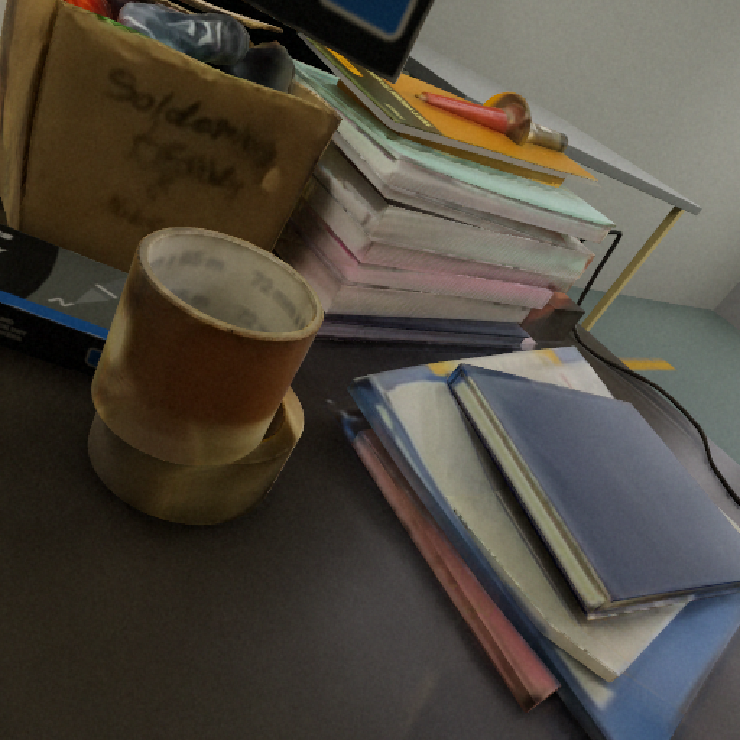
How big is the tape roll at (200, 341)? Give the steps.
Real size ≈ 11.3 cm
Edge pixels: (170, 462), (244, 241)
Size in the image = √((244 - 170)² + (462 - 241)²) = 233 px
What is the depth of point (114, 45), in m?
0.346
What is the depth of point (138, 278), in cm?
24.6
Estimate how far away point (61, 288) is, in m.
0.361
